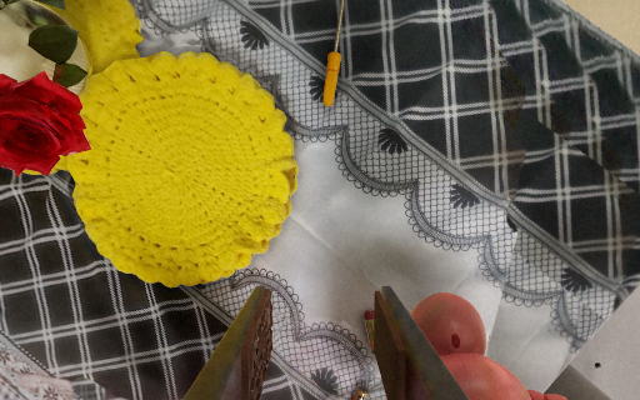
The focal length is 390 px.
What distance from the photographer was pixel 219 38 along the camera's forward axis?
46.6 cm

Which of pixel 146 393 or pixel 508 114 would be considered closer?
pixel 508 114

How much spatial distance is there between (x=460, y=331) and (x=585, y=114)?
0.37 metres

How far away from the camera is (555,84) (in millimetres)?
430

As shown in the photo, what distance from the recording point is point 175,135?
1.518 feet

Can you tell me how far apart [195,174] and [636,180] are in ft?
1.63

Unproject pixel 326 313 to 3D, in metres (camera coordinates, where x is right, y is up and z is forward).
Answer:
(0.008, -0.135, 0.464)

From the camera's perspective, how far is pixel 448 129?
0.44m

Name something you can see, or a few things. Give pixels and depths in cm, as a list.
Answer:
- yellow handled screwdriver (333,65): 44.0 cm
- yellow crochet mat (213,175): 46.4 cm
- rose bouquet (31,120): 31.3 cm

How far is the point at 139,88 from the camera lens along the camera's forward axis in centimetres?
45.8

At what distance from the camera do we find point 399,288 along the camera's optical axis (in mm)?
455

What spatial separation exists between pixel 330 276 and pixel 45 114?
32.6 cm

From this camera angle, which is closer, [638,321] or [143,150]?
[143,150]

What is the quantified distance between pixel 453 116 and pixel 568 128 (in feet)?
0.41

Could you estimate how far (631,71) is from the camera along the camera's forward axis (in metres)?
0.42

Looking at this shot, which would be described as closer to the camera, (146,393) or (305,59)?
(305,59)

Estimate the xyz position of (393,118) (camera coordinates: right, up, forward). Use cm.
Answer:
(8.4, 9.4, 44.9)

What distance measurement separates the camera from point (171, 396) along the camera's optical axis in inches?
19.18
